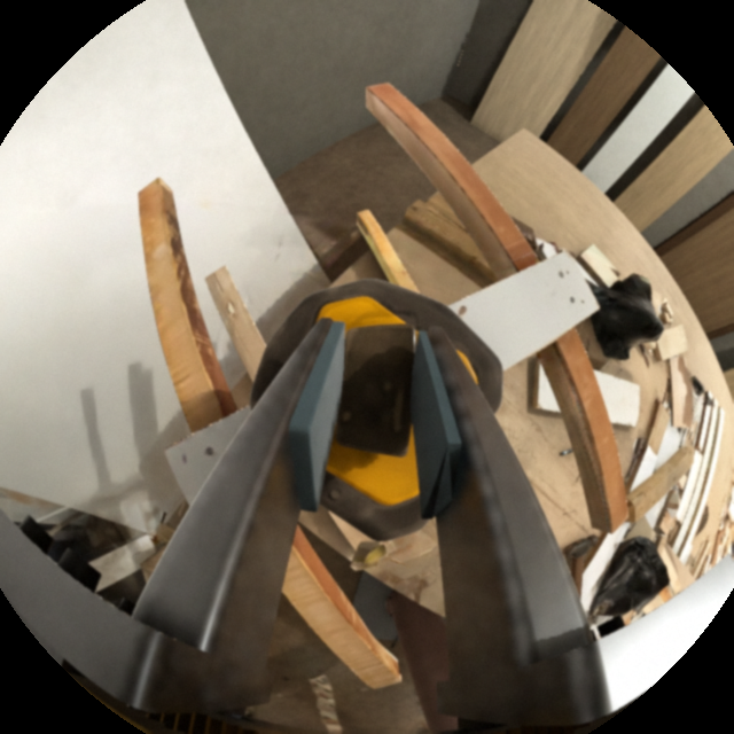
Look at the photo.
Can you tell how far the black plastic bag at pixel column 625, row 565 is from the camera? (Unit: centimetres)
34.4 centimeters
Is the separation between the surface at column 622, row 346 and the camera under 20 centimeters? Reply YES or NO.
NO
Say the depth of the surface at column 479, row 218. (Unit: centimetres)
17.9 centimeters
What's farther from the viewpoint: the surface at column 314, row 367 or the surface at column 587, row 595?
the surface at column 587, row 595
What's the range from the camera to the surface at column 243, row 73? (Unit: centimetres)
67.0 centimeters
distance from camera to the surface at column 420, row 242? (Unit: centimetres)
50.0 centimeters
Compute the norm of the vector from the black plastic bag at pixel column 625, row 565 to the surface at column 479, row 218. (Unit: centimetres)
71.8 centimeters
